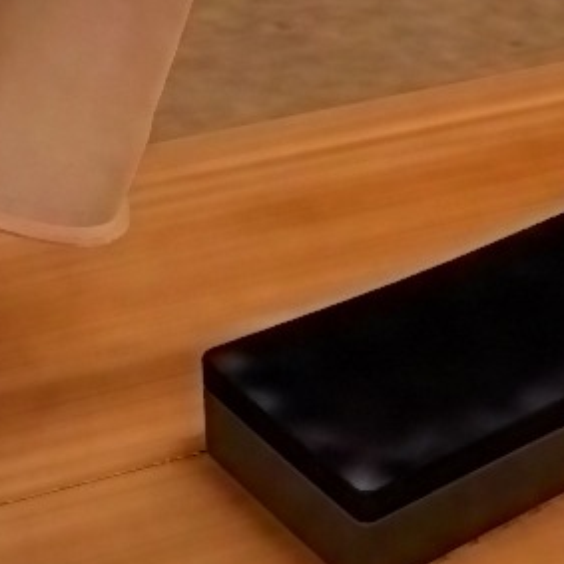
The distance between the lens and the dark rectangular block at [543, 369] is 42.8 cm.
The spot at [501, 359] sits 43.1 cm from the camera.
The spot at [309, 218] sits 54.3 cm from the camera.
